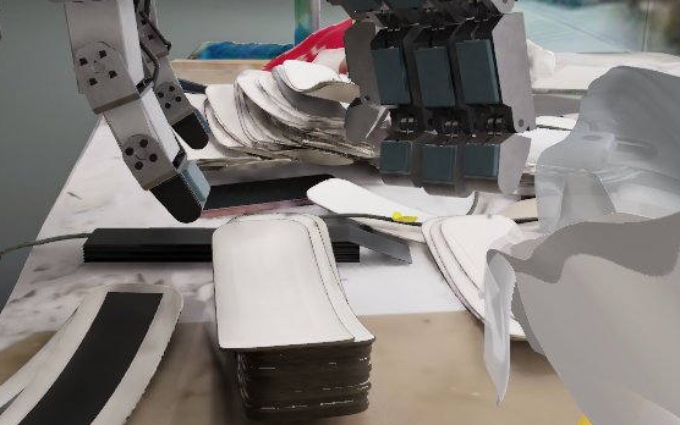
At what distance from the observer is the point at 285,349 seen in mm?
478

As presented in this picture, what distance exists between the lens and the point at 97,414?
21.25 inches

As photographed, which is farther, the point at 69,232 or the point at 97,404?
the point at 69,232

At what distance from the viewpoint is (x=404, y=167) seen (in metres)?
0.49

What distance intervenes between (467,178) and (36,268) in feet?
1.47

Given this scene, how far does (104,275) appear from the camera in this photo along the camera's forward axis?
755 millimetres

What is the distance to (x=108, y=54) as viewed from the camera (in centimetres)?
42.7

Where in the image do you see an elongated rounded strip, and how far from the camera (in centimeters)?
[77, 393], 56.3 centimeters

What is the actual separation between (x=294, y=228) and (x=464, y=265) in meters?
0.15

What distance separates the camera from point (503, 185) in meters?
0.44

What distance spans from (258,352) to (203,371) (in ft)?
0.43

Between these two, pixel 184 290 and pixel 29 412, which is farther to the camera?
pixel 184 290

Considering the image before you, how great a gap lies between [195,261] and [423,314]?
0.21m

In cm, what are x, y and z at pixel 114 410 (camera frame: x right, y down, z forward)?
(-13.2, 11.6, 54.5)

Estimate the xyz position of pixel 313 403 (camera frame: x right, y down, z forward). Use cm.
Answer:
(-1.4, 10.5, 50.5)

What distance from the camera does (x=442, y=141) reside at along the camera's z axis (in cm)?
47.7

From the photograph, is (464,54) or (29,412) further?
(29,412)

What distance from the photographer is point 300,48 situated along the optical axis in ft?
4.74
